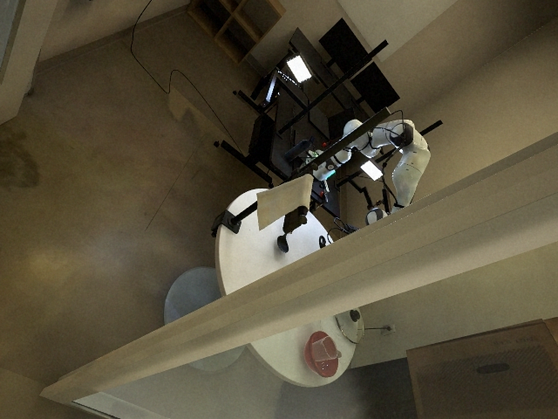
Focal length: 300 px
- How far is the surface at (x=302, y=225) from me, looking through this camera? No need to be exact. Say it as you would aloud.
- Five feet
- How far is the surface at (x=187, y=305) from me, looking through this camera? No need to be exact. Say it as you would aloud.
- Six feet
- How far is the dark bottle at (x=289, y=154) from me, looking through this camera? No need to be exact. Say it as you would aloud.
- Six feet
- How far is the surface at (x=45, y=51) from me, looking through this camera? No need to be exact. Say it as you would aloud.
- Five feet
